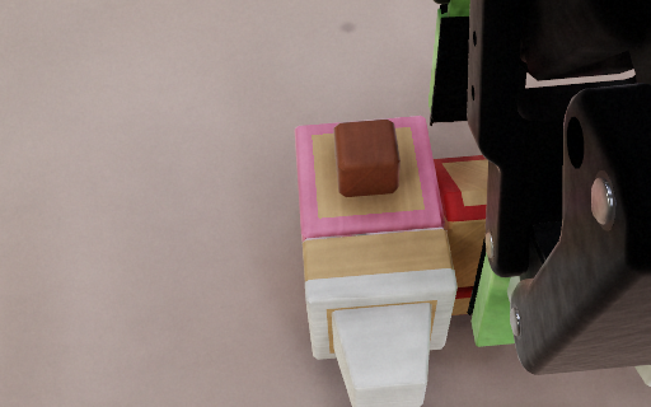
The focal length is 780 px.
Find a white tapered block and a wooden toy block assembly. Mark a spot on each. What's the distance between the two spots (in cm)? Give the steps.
White tapered block: pixel (379, 337), depth ~ 16.2 cm
Wooden toy block assembly: pixel (361, 199), depth ~ 17.4 cm
Offset in the image plane ~ 2.9 cm
Depth offset = 17.4 - 16.2 = 1.2 cm
Straight-line distance = sqrt(offset in the image plane**2 + depth offset**2) = sqrt(2.9**2 + 1.2**2) = 3.1 cm
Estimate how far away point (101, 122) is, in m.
0.252
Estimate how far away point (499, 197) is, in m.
0.129
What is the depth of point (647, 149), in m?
0.077
